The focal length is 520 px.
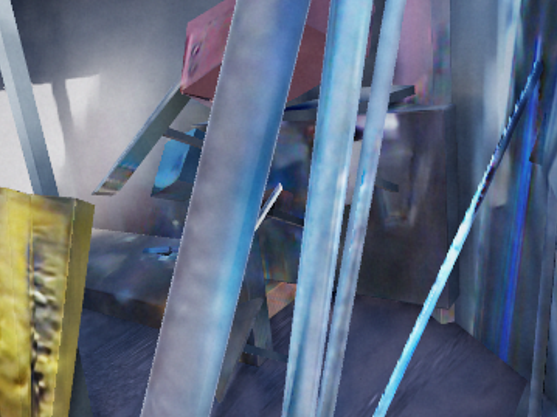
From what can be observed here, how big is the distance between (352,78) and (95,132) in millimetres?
937

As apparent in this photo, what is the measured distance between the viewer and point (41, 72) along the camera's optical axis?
1.22 metres

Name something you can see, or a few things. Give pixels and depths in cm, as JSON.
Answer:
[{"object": "grey pipe", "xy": [207, 224], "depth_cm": 34.5}, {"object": "blue pipe", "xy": [331, 168], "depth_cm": 37.9}, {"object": "yellow tapered panel", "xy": [55, 406], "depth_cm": 51.6}, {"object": "blue-grey pipe", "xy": [348, 278], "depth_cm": 43.3}]

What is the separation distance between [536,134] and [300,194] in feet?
1.06

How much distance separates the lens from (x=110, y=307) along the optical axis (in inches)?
34.38

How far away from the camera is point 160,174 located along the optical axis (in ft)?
2.64

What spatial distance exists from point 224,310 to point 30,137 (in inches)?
32.53

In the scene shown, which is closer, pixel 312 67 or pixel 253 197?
pixel 253 197

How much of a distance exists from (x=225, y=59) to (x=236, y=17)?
0.03 meters

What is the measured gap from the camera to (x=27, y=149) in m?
1.02

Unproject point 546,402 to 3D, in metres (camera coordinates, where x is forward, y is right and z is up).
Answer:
(0.561, 0.280, -0.204)

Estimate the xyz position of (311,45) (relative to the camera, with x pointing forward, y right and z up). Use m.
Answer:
(0.481, 0.028, 0.147)

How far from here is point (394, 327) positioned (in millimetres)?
743

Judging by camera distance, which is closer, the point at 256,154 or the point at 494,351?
the point at 256,154

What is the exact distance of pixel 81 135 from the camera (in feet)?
3.96

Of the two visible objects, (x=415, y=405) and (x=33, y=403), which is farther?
(x=415, y=405)

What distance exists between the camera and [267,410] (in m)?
0.59

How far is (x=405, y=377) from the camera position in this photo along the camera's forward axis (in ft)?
2.06
